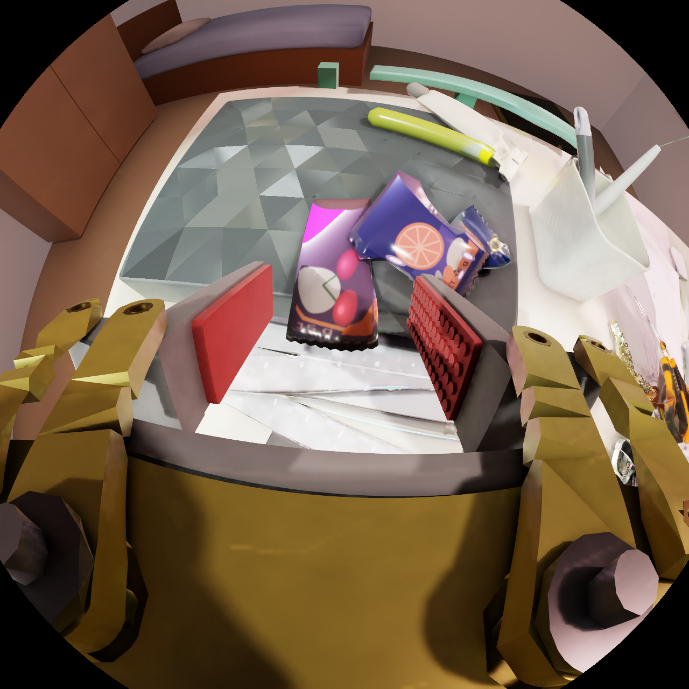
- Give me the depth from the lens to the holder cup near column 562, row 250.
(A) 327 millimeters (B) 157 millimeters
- B
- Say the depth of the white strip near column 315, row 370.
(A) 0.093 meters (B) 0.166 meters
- B
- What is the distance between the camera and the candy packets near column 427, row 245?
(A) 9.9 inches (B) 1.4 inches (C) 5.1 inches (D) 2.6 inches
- C
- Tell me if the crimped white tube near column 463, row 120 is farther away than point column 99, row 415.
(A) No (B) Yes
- B
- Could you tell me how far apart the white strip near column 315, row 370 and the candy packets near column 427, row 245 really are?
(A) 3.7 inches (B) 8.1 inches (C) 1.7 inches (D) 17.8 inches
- A
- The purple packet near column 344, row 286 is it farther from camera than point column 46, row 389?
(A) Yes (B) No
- A
